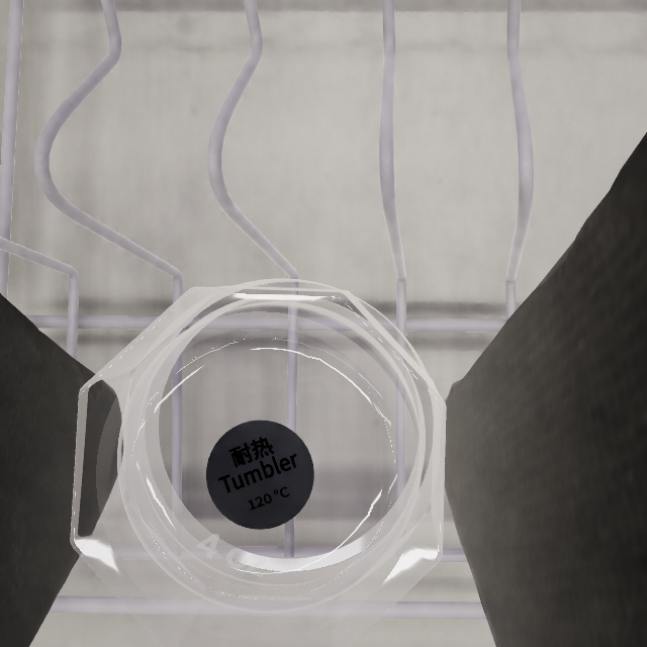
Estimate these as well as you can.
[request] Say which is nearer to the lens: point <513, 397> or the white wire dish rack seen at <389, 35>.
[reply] point <513, 397>
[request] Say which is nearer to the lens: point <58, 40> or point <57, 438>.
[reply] point <57, 438>
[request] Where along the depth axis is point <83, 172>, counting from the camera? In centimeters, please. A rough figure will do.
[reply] 22
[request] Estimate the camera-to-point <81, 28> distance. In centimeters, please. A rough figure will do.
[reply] 23
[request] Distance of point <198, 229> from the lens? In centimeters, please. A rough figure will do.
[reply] 22
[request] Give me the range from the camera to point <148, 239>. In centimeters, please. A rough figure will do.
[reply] 22
